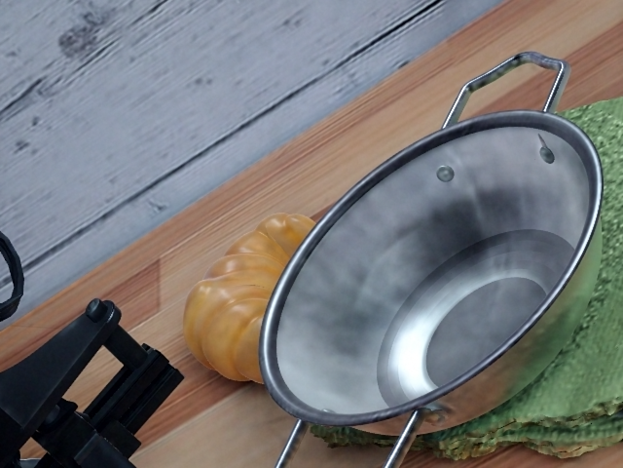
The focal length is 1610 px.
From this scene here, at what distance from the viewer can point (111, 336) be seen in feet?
1.300

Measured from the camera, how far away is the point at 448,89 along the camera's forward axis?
0.511 metres

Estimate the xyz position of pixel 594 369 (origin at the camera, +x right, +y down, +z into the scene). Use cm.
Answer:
(6.5, 3.1, 36.9)

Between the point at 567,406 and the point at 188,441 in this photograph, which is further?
the point at 188,441

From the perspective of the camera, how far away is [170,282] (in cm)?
53.5

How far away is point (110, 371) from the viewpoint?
20.46 inches

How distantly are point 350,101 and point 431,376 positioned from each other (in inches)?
6.38

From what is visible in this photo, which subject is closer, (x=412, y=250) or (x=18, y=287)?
(x=18, y=287)

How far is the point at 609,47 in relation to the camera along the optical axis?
472mm

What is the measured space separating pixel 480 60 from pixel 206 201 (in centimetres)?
11.0

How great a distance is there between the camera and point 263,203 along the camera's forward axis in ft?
1.750

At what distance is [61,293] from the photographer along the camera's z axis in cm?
57.7

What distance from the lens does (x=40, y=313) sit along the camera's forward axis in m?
0.577

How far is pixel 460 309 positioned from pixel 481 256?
1.6 centimetres

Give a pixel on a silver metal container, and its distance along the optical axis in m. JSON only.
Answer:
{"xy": [411, 317], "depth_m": 0.421}

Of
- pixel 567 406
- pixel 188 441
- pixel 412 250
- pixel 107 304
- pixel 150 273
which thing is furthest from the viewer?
pixel 150 273

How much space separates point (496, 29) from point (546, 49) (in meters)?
0.030

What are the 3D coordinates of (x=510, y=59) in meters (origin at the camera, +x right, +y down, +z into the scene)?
(0.053, -0.046, 0.426)
